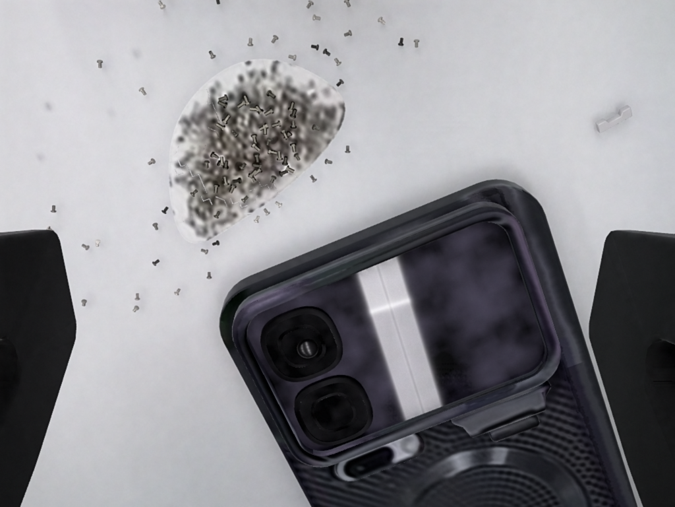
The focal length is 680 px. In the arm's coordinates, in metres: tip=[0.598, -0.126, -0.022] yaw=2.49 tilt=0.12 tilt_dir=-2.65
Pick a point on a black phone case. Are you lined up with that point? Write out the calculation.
Black phone case: at (347, 369)
Where the gripper would land: (317, 153)
Error right in the image: about 0.006 m
Error up in the image: about -0.049 m
Image right, in the arm's axes = (cos(yaw), sin(yaw)) = (cos(2.49), sin(2.49)) = (-0.795, 0.606)
Image up, in the arm's axes = (-sin(yaw), cos(yaw)) = (-0.606, -0.795)
Move = error right * image right + error up * image up = 0.006 * (-0.795, 0.606) + (-0.049) * (-0.606, -0.795) = (0.025, 0.043) m
New position = tip + move = (0.598, -0.126) + (0.025, 0.043) = (0.623, -0.083) m
Distance to move = sqrt(0.025^2 + 0.043^2) = 0.050 m
Lined up (within 0.02 m)? 0.050 >= 0.02, so no
